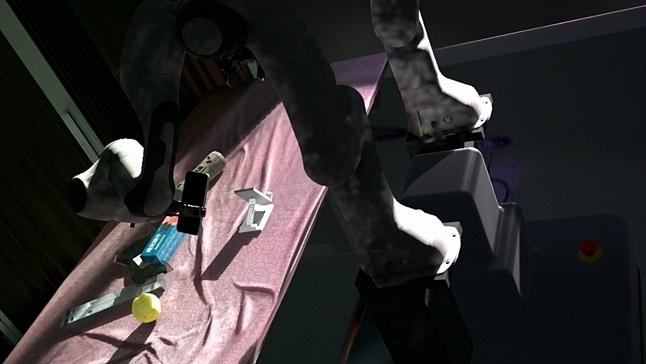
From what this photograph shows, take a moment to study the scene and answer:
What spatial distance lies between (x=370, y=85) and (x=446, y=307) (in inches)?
33.77

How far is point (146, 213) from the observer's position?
142.9 centimetres

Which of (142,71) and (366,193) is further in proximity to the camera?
(366,193)

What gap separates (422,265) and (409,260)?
0.091 ft

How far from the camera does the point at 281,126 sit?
230.6cm

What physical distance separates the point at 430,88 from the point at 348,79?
0.58 meters

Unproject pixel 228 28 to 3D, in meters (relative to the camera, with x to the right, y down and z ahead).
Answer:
(-0.156, -0.252, 1.206)

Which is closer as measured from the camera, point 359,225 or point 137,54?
point 137,54

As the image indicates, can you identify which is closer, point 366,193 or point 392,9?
point 366,193

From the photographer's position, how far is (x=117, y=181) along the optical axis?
1.44 meters

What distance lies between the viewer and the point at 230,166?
2229 mm

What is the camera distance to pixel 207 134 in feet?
8.09

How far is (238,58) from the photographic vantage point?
1906 millimetres

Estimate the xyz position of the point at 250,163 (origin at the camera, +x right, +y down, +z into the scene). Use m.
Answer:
(-0.216, -0.056, 2.196)

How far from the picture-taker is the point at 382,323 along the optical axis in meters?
1.65

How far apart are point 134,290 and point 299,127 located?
0.78 meters

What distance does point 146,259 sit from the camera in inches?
76.05
